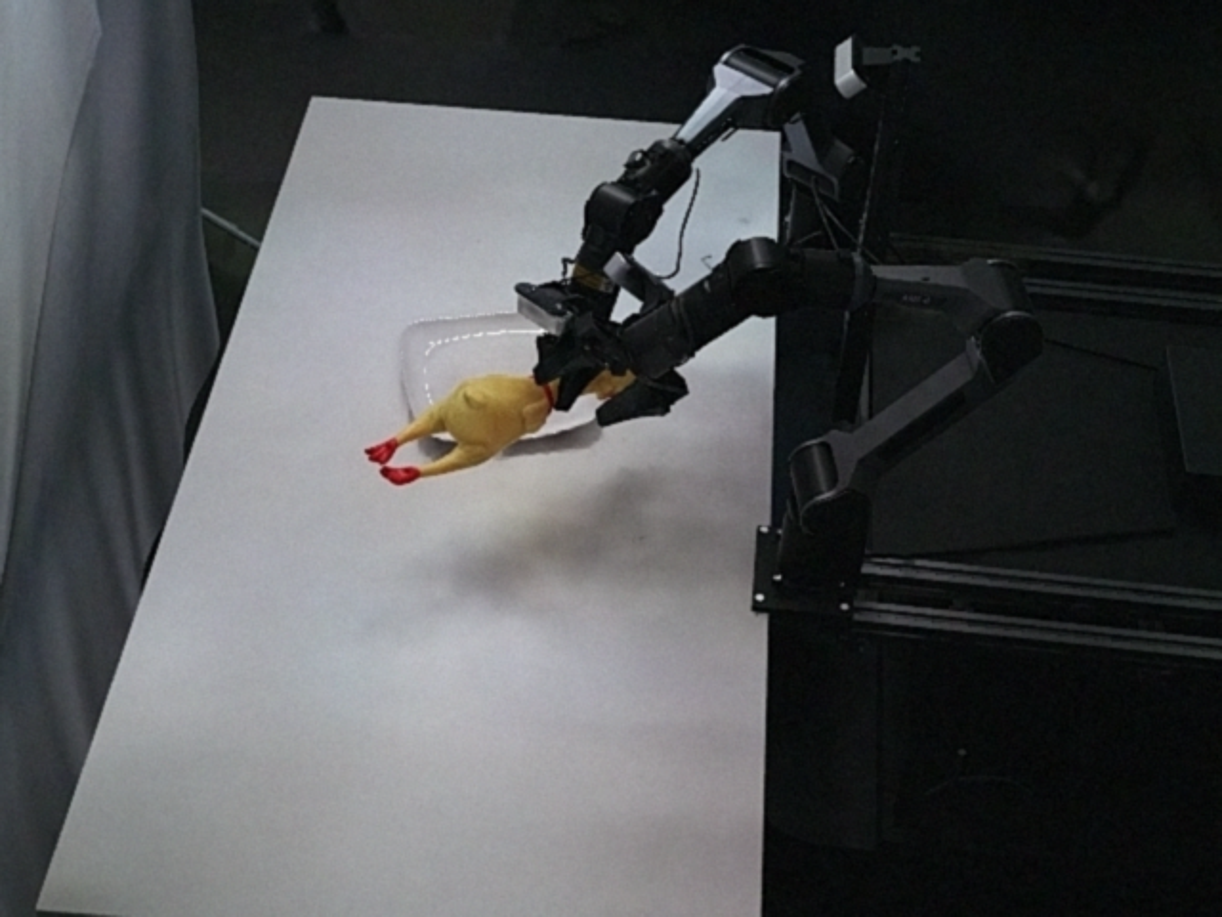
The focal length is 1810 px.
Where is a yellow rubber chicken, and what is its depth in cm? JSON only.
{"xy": [495, 404], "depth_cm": 197.2}
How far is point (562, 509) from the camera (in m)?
2.114
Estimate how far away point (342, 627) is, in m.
1.972
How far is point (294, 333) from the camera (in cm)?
232.5
